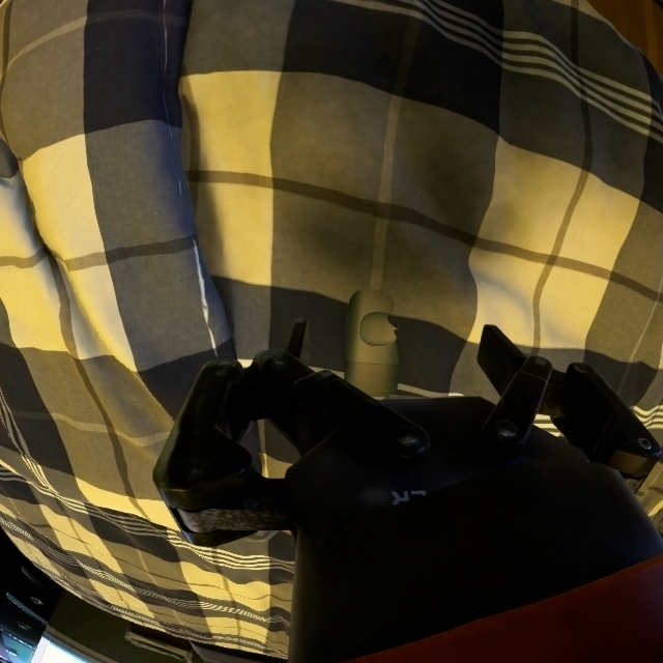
Is the camera closer to pixel x=176, y=386 than to pixel x=350, y=126? Reply YES or NO.
Answer:
NO
Is the camera closer to pixel x=110, y=586 than to pixel x=467, y=359? Reply YES or NO.
Answer:
NO
Is the camera closer to pixel x=483, y=463 than to pixel x=367, y=387? Reply YES or NO.
Answer:
YES
dist pixel x=467, y=359 to pixel x=633, y=378? (in mm)
Answer:
About 246 millimeters, straight-line.
How much distance lies between pixel x=483, y=463 and pixel x=350, y=126, point to point? (in mm)
Answer:
Approximately 187 millimeters.
I'm wondering how far pixel x=110, y=586 is from pixel x=367, y=387. (in mm)
Answer:
Roughly 838 millimeters.
Give me the depth of pixel x=633, y=378. (in mm)
Answer:
272 millimeters from the camera.
